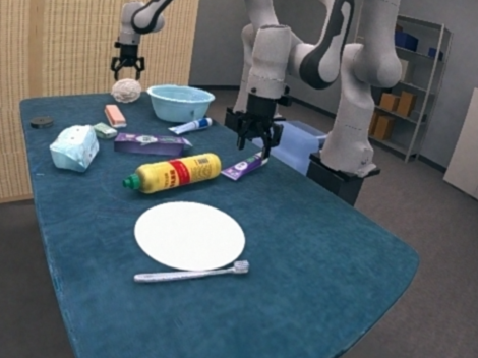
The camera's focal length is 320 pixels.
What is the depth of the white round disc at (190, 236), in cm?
59.6
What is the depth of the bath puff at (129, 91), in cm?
134.4
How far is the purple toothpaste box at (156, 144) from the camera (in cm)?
93.9
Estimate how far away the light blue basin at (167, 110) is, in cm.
116.2
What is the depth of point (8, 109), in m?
1.490
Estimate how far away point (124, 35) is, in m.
1.190
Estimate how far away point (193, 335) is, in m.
0.391
